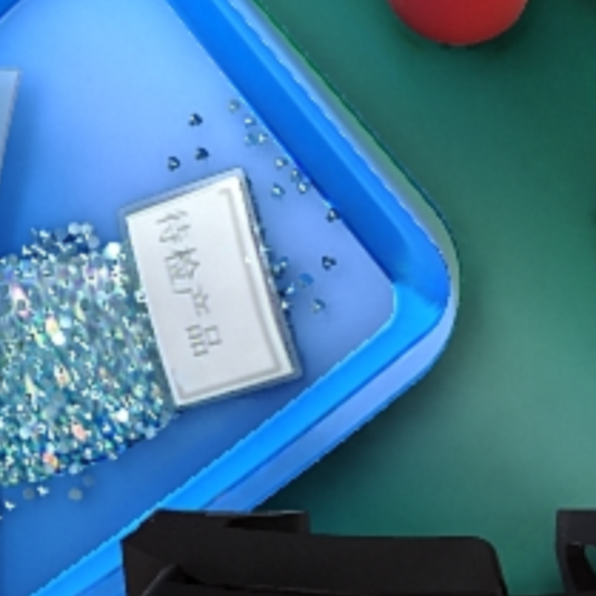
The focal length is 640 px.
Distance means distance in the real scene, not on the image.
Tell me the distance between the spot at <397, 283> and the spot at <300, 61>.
About 10.1 cm.
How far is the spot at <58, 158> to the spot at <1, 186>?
About 3.7 cm.
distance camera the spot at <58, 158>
About 30.2 cm.
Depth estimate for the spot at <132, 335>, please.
About 28.6 cm.
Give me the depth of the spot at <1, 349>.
About 29.8 cm.
